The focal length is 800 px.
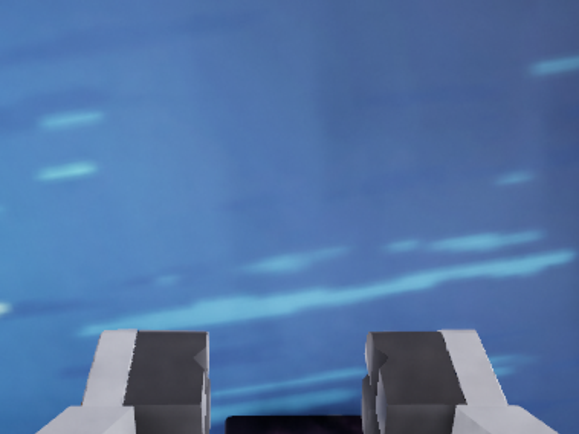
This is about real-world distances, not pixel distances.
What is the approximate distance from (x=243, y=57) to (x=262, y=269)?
0.04m

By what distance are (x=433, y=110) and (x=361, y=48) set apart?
0.02m

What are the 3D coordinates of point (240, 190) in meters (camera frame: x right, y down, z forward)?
(-0.008, -0.005, 0.137)

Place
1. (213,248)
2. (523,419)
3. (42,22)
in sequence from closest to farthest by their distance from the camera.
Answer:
(523,419) → (42,22) → (213,248)

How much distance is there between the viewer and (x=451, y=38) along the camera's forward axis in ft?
0.41

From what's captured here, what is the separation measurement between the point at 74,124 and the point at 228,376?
0.189 ft

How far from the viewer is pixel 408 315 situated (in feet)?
0.49

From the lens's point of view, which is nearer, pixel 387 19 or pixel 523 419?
pixel 523 419

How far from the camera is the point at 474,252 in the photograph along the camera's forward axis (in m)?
0.14

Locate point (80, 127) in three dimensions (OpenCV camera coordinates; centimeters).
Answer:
(-3.5, -1.5, 13.1)

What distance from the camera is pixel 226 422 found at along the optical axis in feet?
0.52

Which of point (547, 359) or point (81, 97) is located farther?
point (547, 359)

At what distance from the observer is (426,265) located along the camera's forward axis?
146 mm

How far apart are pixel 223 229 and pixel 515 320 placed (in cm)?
5.8

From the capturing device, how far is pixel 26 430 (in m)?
0.16

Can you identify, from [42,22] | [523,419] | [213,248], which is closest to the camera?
[523,419]

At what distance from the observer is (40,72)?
0.12m

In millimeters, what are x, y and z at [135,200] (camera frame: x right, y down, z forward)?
(-27, -3, 138)

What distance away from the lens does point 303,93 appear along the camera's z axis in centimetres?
12.9

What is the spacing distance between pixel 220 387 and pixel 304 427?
0.060 ft

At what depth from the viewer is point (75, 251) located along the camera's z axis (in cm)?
14.2

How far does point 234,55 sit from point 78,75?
0.083 feet

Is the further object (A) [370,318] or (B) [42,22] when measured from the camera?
(A) [370,318]
